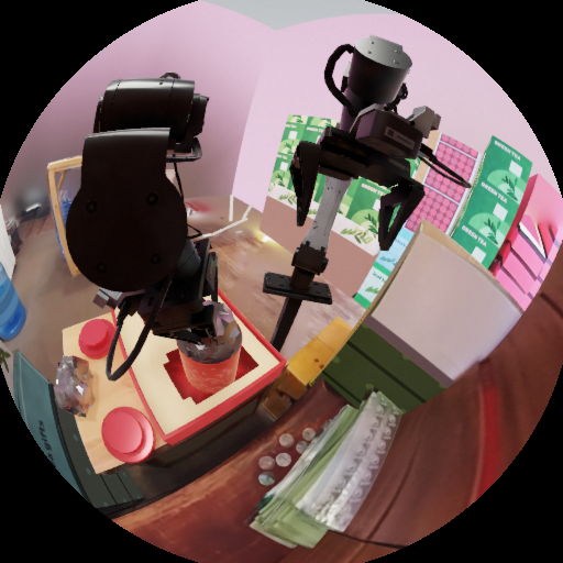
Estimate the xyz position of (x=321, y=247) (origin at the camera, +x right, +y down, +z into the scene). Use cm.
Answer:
(9.7, -8.1, 47.6)

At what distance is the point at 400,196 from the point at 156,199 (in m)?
0.227

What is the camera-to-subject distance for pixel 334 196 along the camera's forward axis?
1.400ft

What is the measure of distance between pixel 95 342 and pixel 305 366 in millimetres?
492

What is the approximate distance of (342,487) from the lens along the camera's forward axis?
148 mm

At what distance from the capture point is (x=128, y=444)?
0.510 ft

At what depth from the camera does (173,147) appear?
0.090 metres

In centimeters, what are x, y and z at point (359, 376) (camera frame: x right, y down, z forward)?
(15.4, 18.9, 35.0)

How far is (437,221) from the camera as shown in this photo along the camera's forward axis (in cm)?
88.0

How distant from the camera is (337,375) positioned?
0.389 meters

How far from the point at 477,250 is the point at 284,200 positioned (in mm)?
1457

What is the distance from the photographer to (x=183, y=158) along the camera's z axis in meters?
0.096

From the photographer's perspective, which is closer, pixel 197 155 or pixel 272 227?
pixel 197 155

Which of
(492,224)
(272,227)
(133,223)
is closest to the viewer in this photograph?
(133,223)

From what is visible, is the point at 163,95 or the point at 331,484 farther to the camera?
the point at 331,484

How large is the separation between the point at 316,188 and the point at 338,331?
110.9 cm

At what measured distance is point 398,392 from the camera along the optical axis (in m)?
0.296
